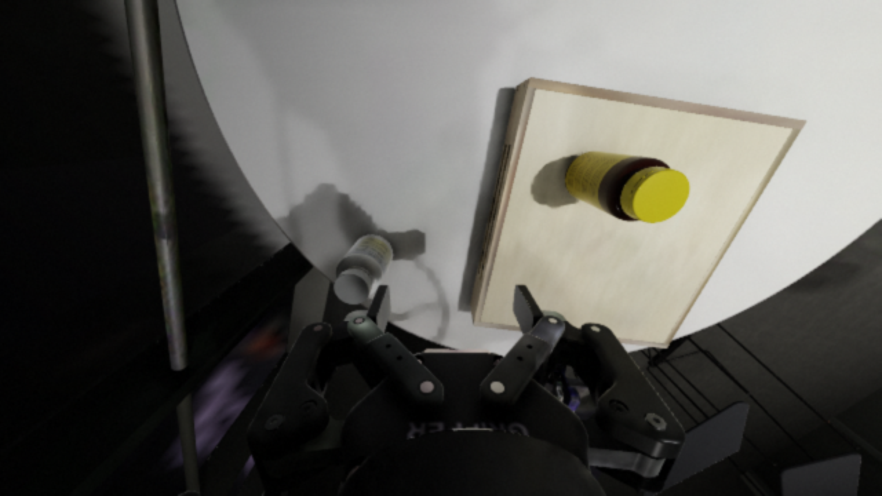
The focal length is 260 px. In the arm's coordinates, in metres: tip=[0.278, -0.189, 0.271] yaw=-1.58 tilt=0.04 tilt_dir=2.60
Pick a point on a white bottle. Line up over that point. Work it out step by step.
White bottle: at (378, 252)
Where the gripper would land: (449, 215)
Gap right in the picture ≈ -0.091 m
Gap up in the picture ≈ -0.037 m
Picture right, in the arm's axes = (cos(yaw), sin(yaw)) = (cos(-1.58), sin(-1.58)) = (-0.009, -1.000)
Picture up, in the arm's axes = (-sin(yaw), cos(yaw)) = (1.000, -0.009)
Move = gap right × picture right + gap up × picture up = -0.091 × (-0.009, -1.000) + (-0.037) × (1.000, -0.009) = (-0.036, 0.091) m
Goal = tip + move = (0.278, -0.189) + (-0.036, 0.091) = (0.242, -0.098) m
Length of the move = √((-0.036)² + 0.091²) = 0.098 m
Lined up to begin with (within 0.02 m)? 0.098 ≥ 0.02, so no
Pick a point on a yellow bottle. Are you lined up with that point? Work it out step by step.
Yellow bottle: at (602, 189)
Where the gripper would land: (449, 215)
Gap right in the picture ≈ 0.124 m
Gap up in the picture ≈ 0.062 m
Picture right, in the arm's axes = (cos(yaw), sin(yaw)) = (cos(-1.58), sin(-1.58)) = (-0.009, -1.000)
Picture up, in the arm's axes = (-sin(yaw), cos(yaw)) = (1.000, -0.009)
Move = gap right × picture right + gap up × picture up = 0.124 × (-0.009, -1.000) + 0.062 × (1.000, -0.009) = (0.061, -0.125) m
Goal = tip + move = (0.278, -0.189) + (0.061, -0.125) = (0.339, -0.314) m
Length of the move = √(0.061² + (-0.125)²) = 0.139 m
Lined up (within 0.02 m)? 0.139 ≥ 0.02, so no
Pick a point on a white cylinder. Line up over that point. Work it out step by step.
White cylinder: at (354, 280)
Where the gripper would land: (449, 215)
Gap right in the picture ≈ -0.105 m
Gap up in the picture ≈ -0.045 m
Picture right, in the arm's axes = (cos(yaw), sin(yaw)) = (cos(-1.58), sin(-1.58)) = (-0.009, -1.000)
Picture up, in the arm's axes = (-sin(yaw), cos(yaw)) = (1.000, -0.009)
Move = gap right × picture right + gap up × picture up = -0.105 × (-0.009, -1.000) + (-0.045) × (1.000, -0.009) = (-0.044, 0.105) m
Goal = tip + move = (0.278, -0.189) + (-0.044, 0.105) = (0.234, -0.084) m
Length of the move = √((-0.044)² + 0.105²) = 0.114 m
Lined up to begin with (within 0.02 m)? 0.114 ≥ 0.02, so no
